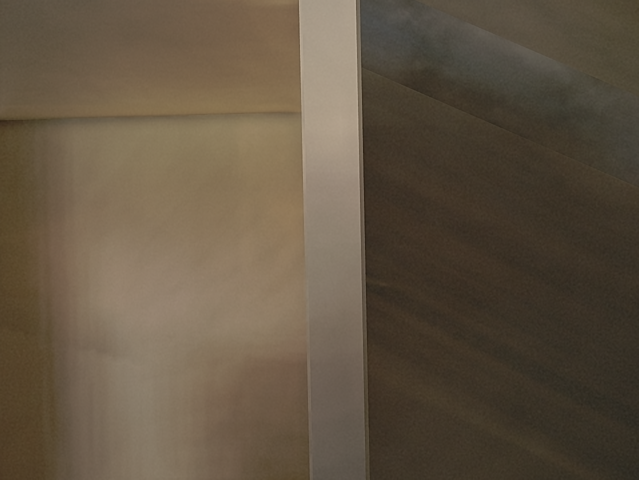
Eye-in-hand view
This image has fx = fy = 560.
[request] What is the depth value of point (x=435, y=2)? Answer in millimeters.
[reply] 159
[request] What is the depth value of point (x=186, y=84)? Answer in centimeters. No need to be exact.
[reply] 11
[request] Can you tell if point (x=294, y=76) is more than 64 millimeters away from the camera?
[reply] Yes
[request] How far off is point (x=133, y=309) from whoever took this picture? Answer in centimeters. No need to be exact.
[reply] 14
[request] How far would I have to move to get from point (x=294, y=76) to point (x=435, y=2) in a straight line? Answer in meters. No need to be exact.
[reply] 0.07
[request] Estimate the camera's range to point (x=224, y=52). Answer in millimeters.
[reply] 91
